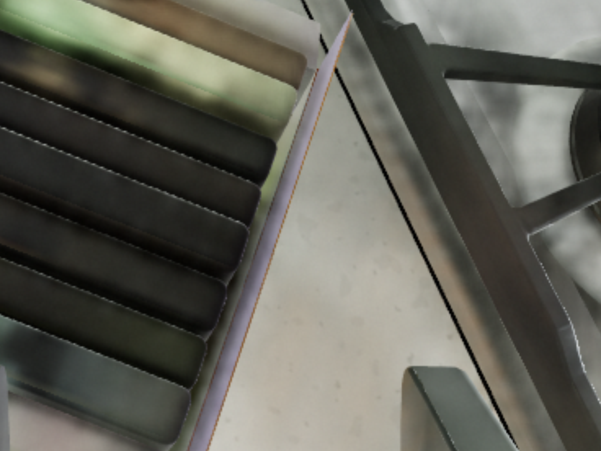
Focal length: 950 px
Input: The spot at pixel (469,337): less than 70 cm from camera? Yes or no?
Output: yes
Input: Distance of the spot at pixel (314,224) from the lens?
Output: about 36.5 cm
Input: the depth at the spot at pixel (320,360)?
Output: about 34.2 cm
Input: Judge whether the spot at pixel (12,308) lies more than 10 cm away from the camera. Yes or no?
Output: yes
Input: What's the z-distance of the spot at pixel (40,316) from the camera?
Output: about 20.7 cm
